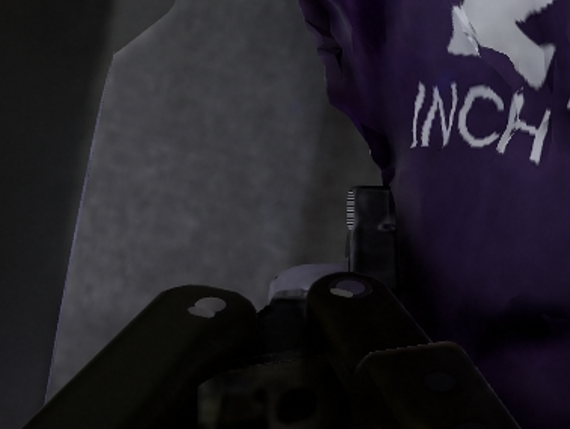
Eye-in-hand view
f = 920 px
how far is the spot at pixel 552,314 from the spot at pixel 223,390 in real life
Use inches. Format: JSON
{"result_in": 1.9}
does the spot at pixel 174,189 exceed 20 inches in distance from the camera
Format: JSON
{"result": false}
What's the camera depth reading for the spot at pixel 223,390 (inches)? Format: JSON
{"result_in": 4.7}
Quick one: depth of the spot at pixel 514,384 (inches)? Format: JSON
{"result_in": 5.0}
Can you tell if the spot at pixel 442,408 is more than 2 inches away from the camera? Format: JSON
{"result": true}
Looking at this photo, what's the depth of the spot at pixel 552,314 (inches)? Format: JSON
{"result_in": 5.2}
How far into the scene is the spot at pixel 502,182, counting from the camera (inches)? Format: JSON
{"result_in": 5.0}
